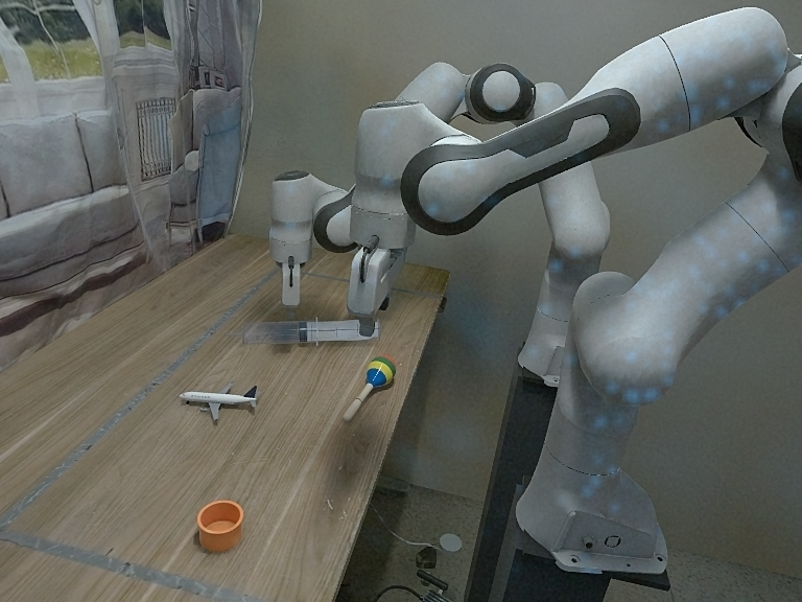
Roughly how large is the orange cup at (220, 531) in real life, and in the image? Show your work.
Actual span ≈ 6.7 cm
Endpoints: (220, 500), (220, 551)
Span in pixels = 551 - 500 = 51 px
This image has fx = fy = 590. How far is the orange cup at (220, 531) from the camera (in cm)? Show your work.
Depth = focal length · actual span / span in pixels = 590 · 6.7 / 51 = 77.5 cm
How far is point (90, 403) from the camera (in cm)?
105.2
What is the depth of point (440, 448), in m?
2.118
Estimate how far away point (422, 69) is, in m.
1.654
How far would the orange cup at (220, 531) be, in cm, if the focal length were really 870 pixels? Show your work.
Depth = focal length · actual span / span in pixels = 870 · 6.7 / 51 = 114.3 cm
